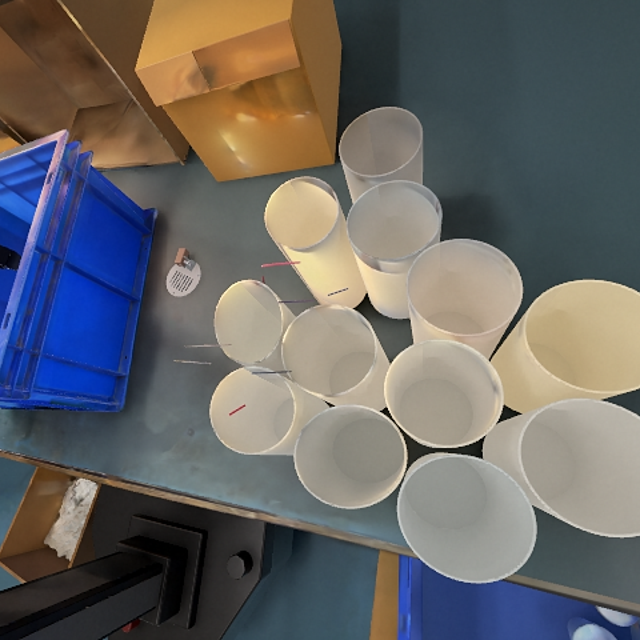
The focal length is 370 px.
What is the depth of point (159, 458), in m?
0.568
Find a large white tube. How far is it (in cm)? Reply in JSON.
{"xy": [380, 220], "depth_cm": 42.2}
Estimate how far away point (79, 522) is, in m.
1.352
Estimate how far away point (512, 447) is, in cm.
27.4
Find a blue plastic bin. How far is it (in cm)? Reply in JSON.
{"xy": [92, 248], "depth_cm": 60.2}
